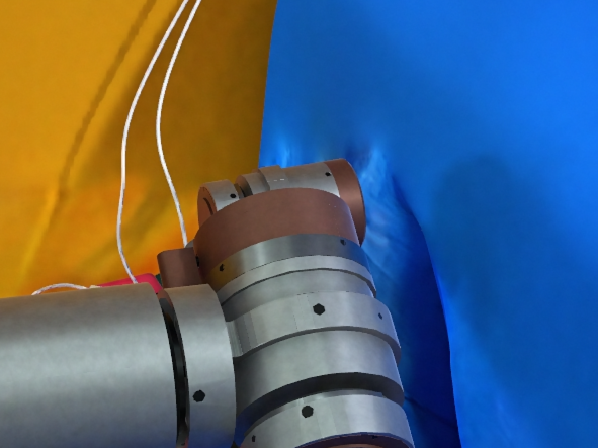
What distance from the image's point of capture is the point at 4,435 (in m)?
1.205

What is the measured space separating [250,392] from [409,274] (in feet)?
1.969

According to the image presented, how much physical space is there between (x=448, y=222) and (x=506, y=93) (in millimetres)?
109

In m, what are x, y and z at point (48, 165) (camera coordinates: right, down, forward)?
(-0.228, -0.053, 2.113)

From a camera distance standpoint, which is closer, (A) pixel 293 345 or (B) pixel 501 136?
(A) pixel 293 345

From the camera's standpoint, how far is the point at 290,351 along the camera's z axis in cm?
124.3

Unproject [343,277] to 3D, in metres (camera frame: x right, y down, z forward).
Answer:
(0.024, 0.029, 1.278)

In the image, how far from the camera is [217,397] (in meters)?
1.237

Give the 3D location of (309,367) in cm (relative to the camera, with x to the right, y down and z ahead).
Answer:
(0.5, 7.6, 123.7)

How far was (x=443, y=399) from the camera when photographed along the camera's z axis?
183.7 centimetres

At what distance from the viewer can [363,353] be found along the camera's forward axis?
4.105 feet

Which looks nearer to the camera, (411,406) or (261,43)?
(411,406)

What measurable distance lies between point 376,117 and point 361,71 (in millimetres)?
45

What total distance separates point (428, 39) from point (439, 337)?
0.233 meters

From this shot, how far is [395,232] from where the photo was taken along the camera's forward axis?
6.021 feet

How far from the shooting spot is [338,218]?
1304 mm

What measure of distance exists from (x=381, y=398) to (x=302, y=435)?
0.051 m

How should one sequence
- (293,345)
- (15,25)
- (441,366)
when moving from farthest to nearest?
(15,25), (441,366), (293,345)

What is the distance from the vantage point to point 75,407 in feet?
3.976

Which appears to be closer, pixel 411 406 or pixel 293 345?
pixel 293 345

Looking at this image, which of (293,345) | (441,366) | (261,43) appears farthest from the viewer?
(261,43)

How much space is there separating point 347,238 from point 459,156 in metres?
0.456

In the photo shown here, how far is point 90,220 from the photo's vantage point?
2168 mm
